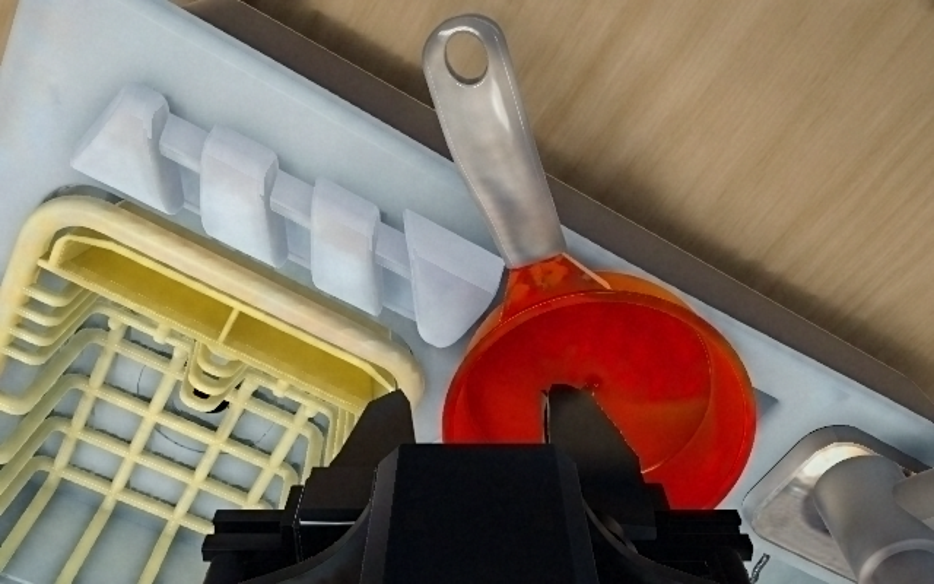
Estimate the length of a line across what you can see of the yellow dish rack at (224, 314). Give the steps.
Actual size ≈ 13.9 cm
Edge pixels: (26, 389), (422, 389)
Size in the image = 422 - 26 = 396 px
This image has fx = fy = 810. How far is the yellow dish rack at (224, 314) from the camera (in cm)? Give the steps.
Depth = focal length * actual size / size in the image = 810 * 13.9 / 396 = 28.4 cm
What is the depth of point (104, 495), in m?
0.36
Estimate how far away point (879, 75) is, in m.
0.30
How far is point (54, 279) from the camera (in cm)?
28.5
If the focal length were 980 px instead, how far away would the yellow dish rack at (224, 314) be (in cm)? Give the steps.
Depth = focal length * actual size / size in the image = 980 * 13.9 / 396 = 34.4 cm
